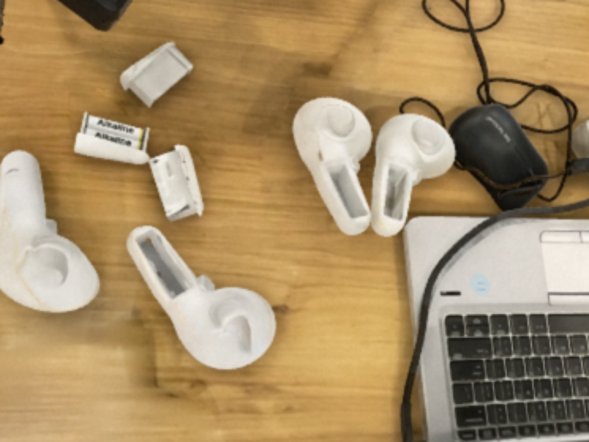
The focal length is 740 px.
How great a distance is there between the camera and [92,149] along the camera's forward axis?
22.24 inches

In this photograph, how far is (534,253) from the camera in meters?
0.64

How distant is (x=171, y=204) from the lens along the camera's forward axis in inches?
22.50

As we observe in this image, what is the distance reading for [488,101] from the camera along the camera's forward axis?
691mm

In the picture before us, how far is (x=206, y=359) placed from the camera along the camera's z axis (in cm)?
52.5

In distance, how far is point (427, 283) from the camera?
1.975 ft

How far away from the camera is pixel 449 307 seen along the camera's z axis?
1.985 feet

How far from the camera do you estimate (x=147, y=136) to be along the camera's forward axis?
1.920ft

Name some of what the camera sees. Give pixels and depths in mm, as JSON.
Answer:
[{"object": "black computer mouse", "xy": [499, 131], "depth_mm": 651}, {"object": "white battery pack", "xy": [120, 142], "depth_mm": 575}, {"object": "white controller", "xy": [225, 322], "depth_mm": 518}, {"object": "laptop", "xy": [542, 318], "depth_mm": 624}]
